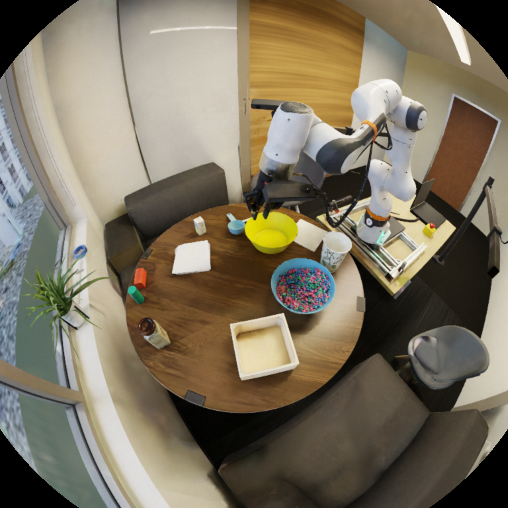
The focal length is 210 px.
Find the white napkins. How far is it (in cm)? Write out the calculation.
Pixel: (186, 260)
Edge pixels: (174, 260), (210, 255)
Apparent size = √((210 - 174)² + (260 - 255)²) = 36 px
Real size ≈ 12.2 cm
Distance from the camera = focal length · real size / apparent size = 210 · 12.2 / 36 = 71.2 cm
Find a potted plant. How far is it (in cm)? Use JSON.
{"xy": [66, 311], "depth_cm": 60.8}
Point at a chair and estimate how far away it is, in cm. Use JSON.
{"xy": [469, 358], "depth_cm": 62.3}
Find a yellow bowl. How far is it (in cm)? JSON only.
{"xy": [266, 233], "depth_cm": 76.0}
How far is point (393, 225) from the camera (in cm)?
104.7
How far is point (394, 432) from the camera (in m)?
0.682
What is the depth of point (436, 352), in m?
0.900
